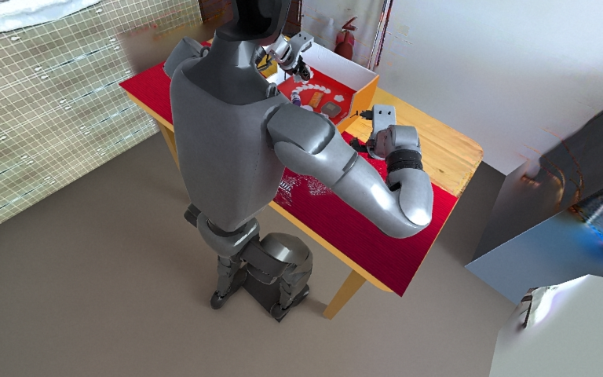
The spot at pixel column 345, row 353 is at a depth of 4 ft.
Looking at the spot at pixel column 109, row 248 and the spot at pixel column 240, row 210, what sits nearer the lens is the spot at pixel column 240, row 210.
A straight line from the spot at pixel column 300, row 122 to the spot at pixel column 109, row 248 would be 5 ft long.
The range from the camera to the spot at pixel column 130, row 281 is 4 ft.
